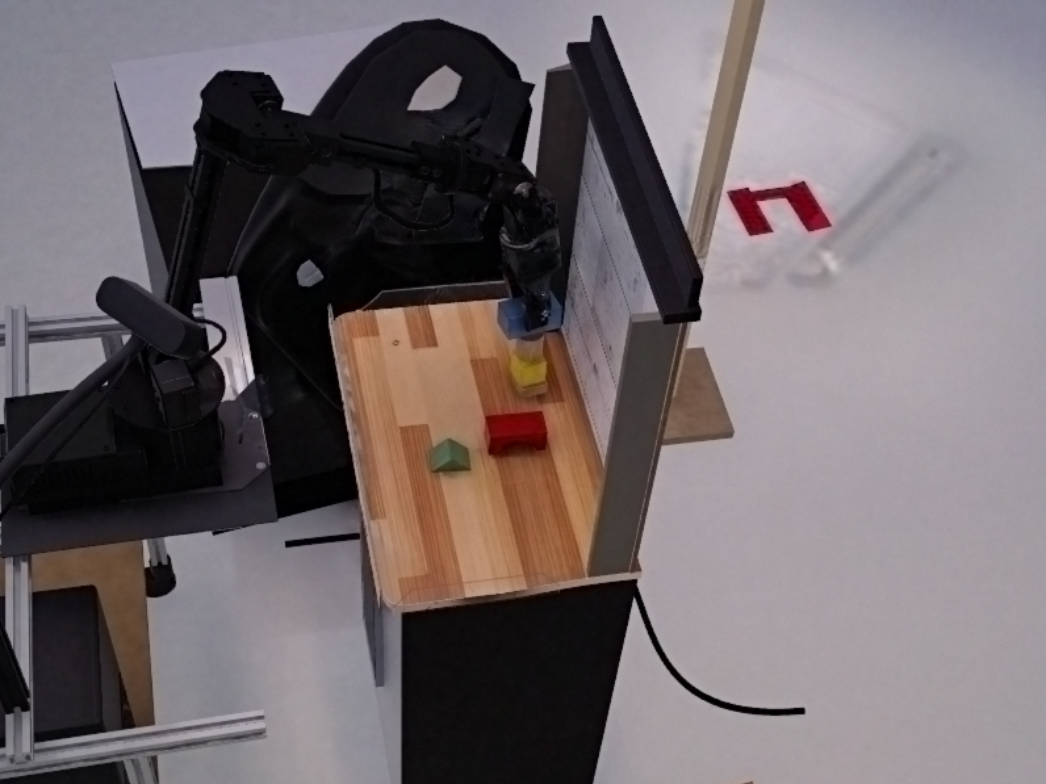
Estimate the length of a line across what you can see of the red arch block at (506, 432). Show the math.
True span ≈ 6.5 cm
Edges: (483, 435), (546, 429)
Span in the image = √((546 - 483)² + (435 - 429)²) = 63 px
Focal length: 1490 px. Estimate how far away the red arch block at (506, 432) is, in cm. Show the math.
Depth = focal length × true span / span in the image = 1490 × 6.5 / 63 = 153.7 cm
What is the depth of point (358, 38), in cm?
201.5
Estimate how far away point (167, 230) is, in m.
1.75
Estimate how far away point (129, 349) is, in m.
1.10
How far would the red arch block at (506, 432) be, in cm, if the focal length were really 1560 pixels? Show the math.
Depth = focal length × true span / span in the image = 1560 × 6.5 / 63 = 161.0 cm
